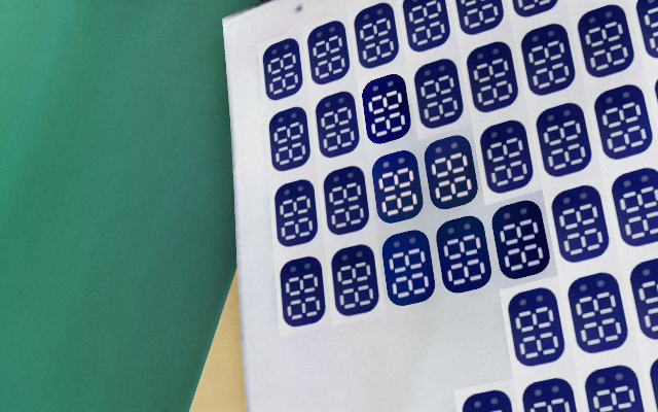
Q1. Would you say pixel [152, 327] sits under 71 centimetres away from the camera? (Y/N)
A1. Y

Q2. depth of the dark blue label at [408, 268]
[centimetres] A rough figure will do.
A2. ~30 centimetres

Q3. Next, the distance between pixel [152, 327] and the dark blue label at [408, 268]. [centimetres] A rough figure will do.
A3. ~8 centimetres

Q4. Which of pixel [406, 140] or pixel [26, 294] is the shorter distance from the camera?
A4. Pixel [406, 140]

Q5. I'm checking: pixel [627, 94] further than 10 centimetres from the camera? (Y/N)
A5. Y

